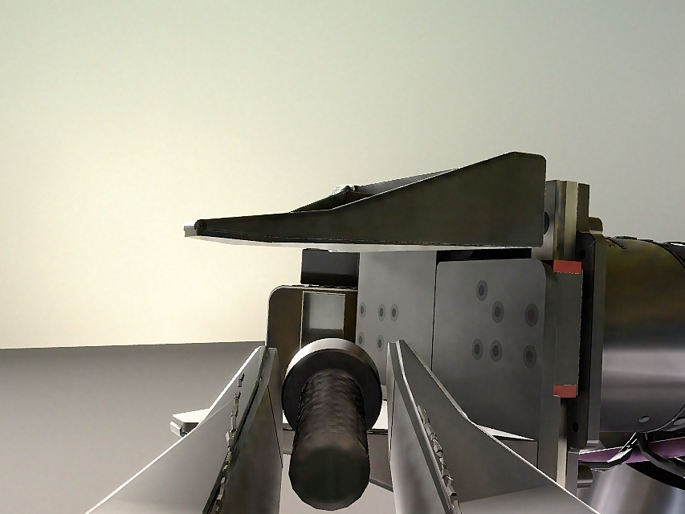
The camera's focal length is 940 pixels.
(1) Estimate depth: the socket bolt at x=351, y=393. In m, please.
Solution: 0.135 metres
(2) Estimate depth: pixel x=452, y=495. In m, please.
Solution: 0.087 metres
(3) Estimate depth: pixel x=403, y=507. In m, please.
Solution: 0.126 metres
